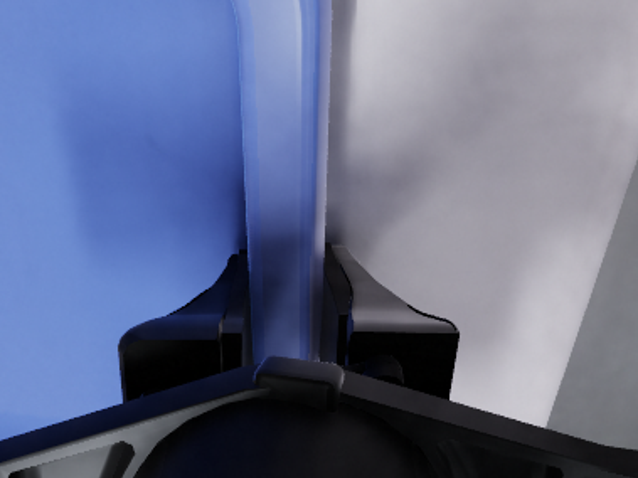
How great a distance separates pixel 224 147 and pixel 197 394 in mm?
85

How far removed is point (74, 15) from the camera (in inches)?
6.82

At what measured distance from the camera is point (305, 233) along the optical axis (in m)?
0.164

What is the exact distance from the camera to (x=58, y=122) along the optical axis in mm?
192

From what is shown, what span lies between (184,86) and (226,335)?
70 millimetres

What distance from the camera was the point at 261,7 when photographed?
0.134 m

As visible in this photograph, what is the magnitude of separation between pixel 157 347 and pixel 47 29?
88 millimetres

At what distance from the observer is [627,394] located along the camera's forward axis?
4.156ft

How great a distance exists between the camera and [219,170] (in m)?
0.194

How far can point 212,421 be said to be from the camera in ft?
0.379

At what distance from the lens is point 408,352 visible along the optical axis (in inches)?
5.39

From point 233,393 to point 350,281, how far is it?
0.206ft

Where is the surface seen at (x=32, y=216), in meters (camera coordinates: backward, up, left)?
(-0.213, 0.007, 0.083)

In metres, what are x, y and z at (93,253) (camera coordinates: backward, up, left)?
(-0.218, -0.004, 0.067)

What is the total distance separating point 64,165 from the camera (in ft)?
0.658

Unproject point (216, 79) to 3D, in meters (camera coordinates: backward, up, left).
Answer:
(-0.178, 0.038, 0.025)

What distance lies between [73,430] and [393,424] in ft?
0.174
